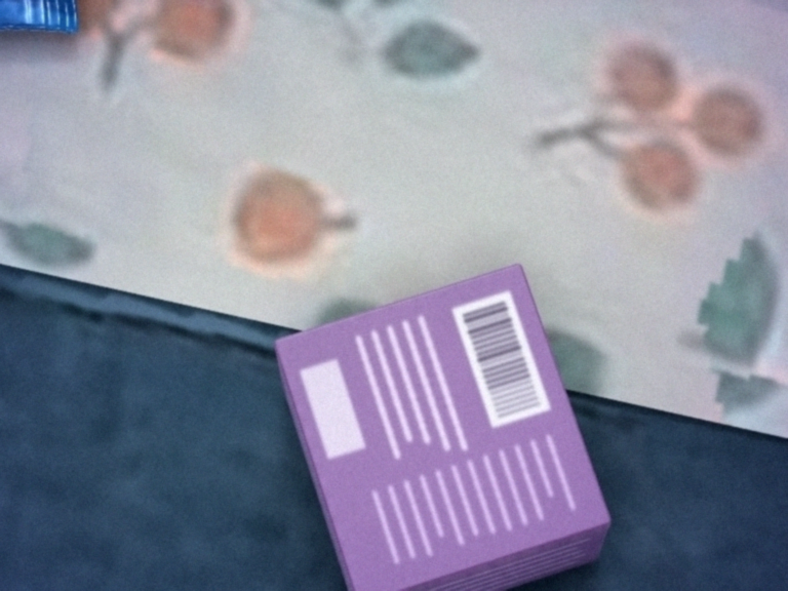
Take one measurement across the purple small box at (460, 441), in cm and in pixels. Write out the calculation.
Physical size ≈ 6.3 cm
Edges: (315, 488), (571, 406)
Size in pixels = √((571 − 315)² + (488 − 406)²) = 269 px
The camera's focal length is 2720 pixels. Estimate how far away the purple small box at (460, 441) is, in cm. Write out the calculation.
Distance from the camera = focal length × physical size ÷ size in pixels = 2720 × 6.3 ÷ 269 = 63.7 cm
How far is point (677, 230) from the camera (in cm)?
69.6
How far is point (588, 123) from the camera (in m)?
0.705
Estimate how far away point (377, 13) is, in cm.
71.4
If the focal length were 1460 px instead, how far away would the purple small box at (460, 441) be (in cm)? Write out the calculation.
Distance from the camera = focal length × physical size ÷ size in pixels = 1460 × 6.3 ÷ 269 = 34.2 cm
